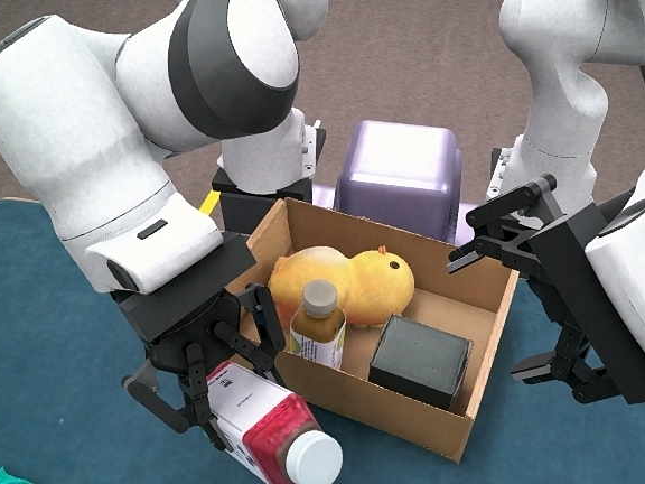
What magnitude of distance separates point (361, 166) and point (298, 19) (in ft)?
1.115

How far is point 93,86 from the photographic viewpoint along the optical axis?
41.1 cm

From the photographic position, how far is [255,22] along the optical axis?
1.343 ft

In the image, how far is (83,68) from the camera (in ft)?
1.340

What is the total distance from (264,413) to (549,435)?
18.45 inches

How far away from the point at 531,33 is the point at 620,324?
0.655m

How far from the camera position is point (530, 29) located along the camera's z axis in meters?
0.824

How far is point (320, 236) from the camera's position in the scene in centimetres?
97.4

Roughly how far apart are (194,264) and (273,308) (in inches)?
4.93

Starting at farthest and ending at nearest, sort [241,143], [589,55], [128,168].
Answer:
[241,143] > [589,55] > [128,168]

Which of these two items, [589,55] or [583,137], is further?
[583,137]

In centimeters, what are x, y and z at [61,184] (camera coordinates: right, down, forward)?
(-17.0, -3.7, 40.9)

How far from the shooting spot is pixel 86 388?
85.0cm

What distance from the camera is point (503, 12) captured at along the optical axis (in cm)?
85.0

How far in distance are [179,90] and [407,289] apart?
522 millimetres

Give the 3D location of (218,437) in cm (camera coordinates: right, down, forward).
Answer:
(-8.4, 15.9, 50.9)

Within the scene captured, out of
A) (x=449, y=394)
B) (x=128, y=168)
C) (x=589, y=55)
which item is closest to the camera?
(x=128, y=168)

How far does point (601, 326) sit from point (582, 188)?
0.795m

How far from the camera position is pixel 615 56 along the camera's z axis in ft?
2.719

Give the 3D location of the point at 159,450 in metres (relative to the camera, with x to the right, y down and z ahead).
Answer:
(-0.203, 0.261, 0.783)

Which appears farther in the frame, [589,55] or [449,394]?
[589,55]

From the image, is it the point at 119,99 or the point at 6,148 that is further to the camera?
the point at 119,99

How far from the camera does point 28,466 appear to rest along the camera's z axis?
0.772 m
